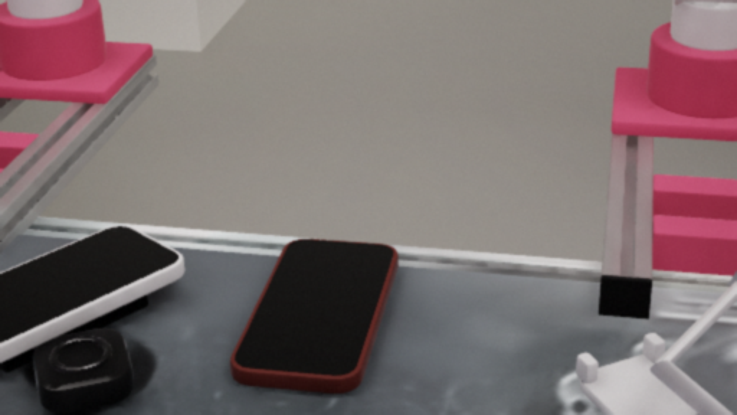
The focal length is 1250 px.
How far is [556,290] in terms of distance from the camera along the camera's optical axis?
2.562 ft

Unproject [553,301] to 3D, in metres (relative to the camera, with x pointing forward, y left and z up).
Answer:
(0.769, -0.114, -0.058)

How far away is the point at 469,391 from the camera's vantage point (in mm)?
691

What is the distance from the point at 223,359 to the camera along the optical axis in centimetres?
72.3

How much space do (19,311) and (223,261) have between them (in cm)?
14.9

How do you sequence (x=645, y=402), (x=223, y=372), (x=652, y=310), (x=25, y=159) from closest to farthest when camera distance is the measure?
(x=645, y=402), (x=223, y=372), (x=652, y=310), (x=25, y=159)

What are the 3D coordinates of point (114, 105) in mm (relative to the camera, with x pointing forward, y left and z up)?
(1010, 205, 82)

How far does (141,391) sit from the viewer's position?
69.8 centimetres

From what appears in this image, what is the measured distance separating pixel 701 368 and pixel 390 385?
0.576 ft

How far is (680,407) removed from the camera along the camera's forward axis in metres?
0.662

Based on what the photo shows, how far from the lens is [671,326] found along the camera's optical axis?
74.2 cm

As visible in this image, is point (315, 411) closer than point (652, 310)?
Yes

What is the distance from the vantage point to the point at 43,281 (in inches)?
29.51

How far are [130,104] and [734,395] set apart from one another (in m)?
0.570

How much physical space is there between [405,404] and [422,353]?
0.160 ft

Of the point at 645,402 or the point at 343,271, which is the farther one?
the point at 343,271

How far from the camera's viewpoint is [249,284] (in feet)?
2.611
